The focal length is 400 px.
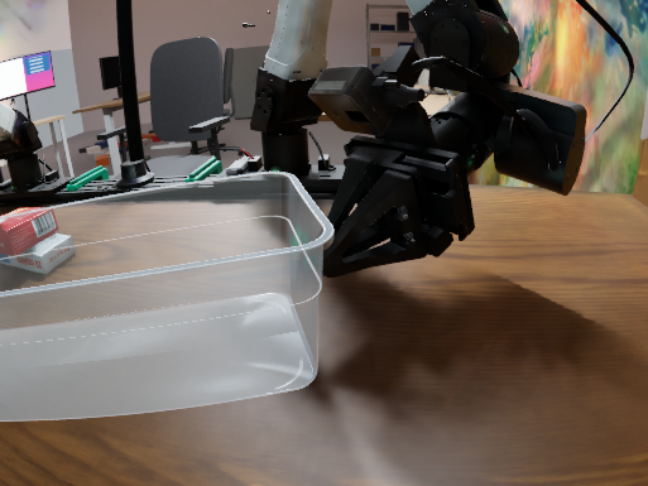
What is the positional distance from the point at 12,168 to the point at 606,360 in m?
0.850

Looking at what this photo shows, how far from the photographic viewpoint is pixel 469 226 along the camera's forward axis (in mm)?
265

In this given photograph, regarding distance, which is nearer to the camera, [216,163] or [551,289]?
[551,289]

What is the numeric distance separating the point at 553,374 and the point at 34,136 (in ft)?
2.568

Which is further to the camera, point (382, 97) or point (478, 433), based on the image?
point (382, 97)

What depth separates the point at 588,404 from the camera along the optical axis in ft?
0.647

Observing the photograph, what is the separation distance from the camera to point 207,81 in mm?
1872

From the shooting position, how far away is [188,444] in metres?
0.192

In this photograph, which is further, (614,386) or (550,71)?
(550,71)

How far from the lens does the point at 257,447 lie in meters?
0.192

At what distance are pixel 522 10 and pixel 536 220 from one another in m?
0.948

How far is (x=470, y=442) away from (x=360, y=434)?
0.060 m

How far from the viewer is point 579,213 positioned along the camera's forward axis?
46.2cm

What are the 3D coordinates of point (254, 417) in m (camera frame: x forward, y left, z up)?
(0.212, 0.039, -0.100)

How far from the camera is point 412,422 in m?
0.205

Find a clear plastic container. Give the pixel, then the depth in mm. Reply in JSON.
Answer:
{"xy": [191, 259], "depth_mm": 296}

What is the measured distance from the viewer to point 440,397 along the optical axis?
8.67 inches

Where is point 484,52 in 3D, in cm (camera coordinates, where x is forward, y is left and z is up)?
(24.9, -11.5, 13.6)
